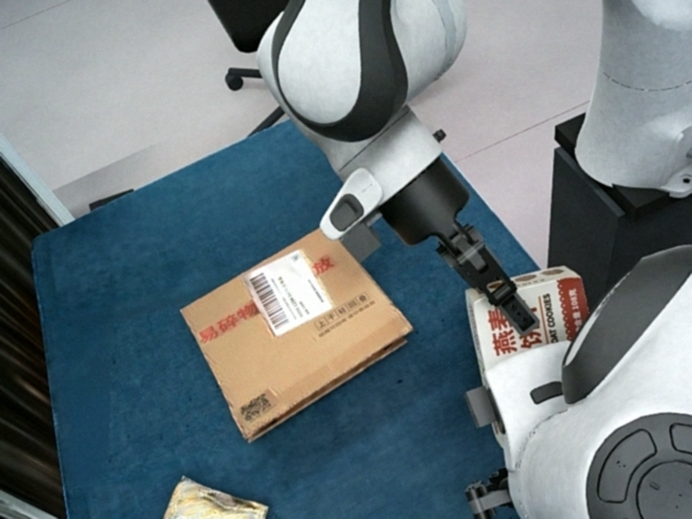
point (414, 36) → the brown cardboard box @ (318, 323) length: 34.7 centimetres
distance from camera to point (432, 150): 55.8 centimetres
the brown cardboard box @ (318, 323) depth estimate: 70.1 centimetres
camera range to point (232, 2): 176.4 centimetres
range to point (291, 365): 67.8 centimetres
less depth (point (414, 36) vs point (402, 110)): point (414, 36)
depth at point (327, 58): 41.7 centimetres
